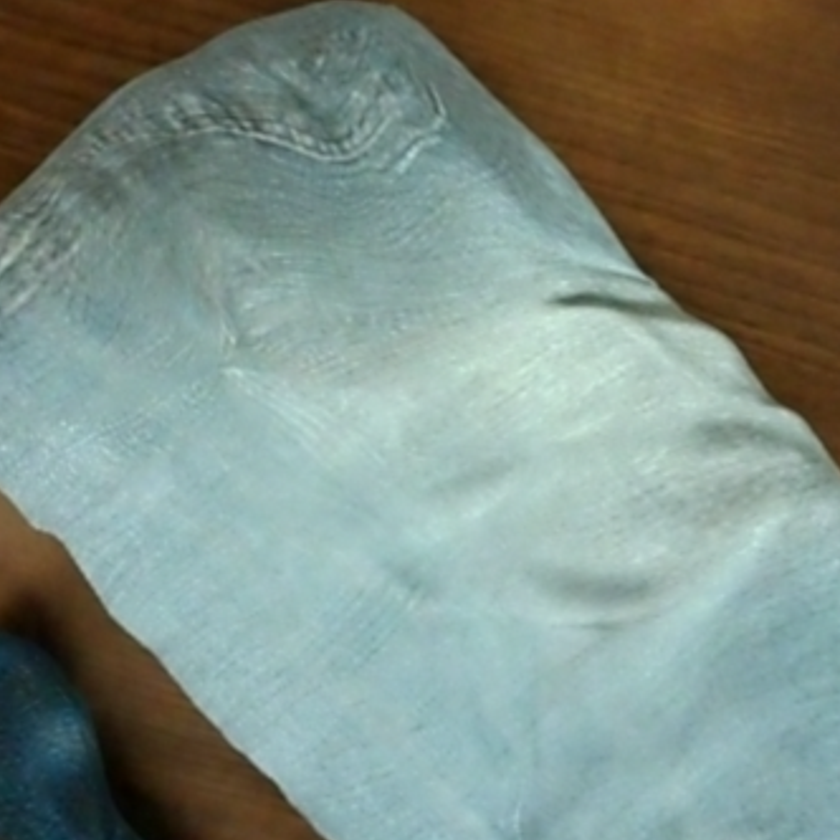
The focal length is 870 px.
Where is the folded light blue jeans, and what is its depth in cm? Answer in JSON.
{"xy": [277, 307], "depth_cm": 16.7}
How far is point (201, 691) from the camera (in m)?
0.191
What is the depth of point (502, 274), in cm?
16.8
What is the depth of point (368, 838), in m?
0.196
